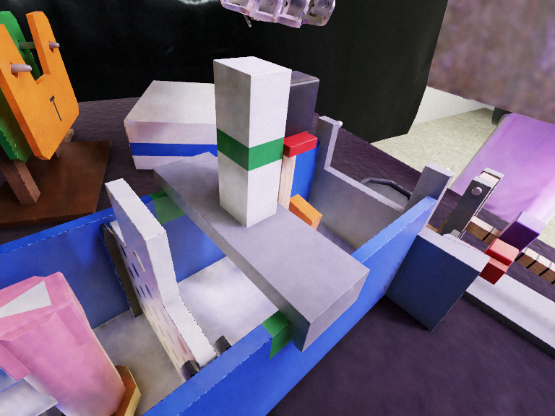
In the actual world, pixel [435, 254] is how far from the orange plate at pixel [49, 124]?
The real-world distance between pixel [435, 254] and the orange plate at pixel [49, 124] is approximately 16.1 in.
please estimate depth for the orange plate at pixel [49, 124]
The z-distance from the camera to the orange plate at pixel [49, 124] is 12.4 in.
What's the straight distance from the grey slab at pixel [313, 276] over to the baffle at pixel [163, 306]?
The straight-line distance between the grey slab at pixel [313, 276] and the baffle at pixel [163, 306] is 2.7 in.
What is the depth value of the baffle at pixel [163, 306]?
The camera is separated from the baffle at pixel [163, 306] by 5.0 in.
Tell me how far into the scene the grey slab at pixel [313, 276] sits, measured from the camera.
The grey slab at pixel [313, 276] sits 5.2 in from the camera.
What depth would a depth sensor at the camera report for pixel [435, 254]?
Measured from the camera, pixel [435, 254] is 8.9 in away.
